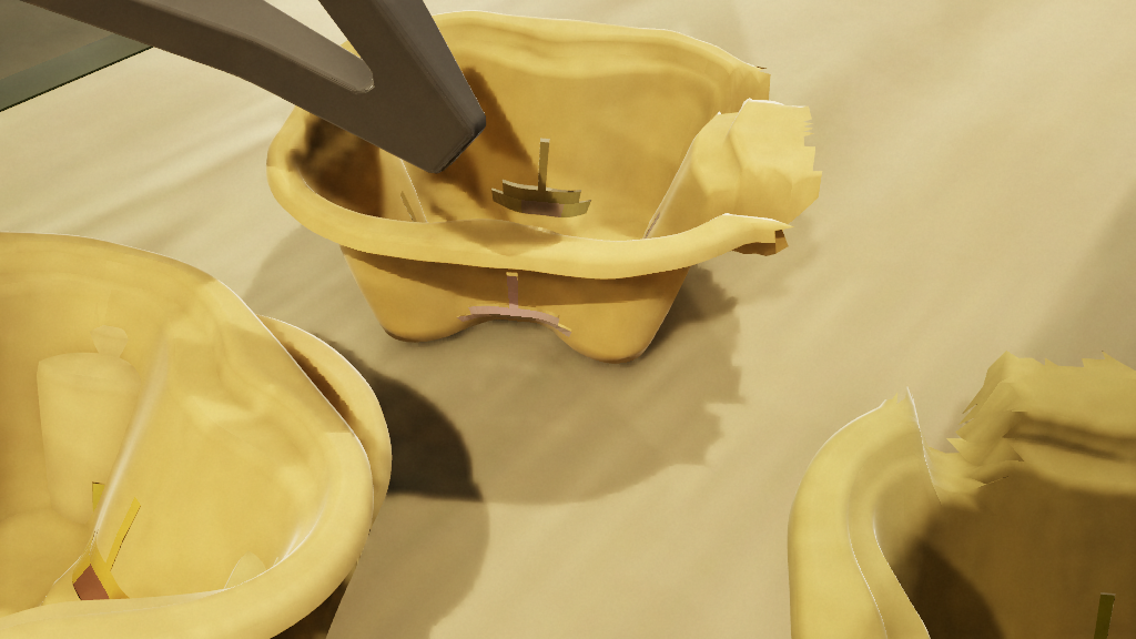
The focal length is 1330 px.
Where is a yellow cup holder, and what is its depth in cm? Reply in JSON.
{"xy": [543, 255], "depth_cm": 24.6}
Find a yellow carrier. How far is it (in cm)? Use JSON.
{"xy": [99, 411], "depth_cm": 21.8}
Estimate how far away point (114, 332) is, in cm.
22.0
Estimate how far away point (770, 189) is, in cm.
27.3
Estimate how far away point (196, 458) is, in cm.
19.2
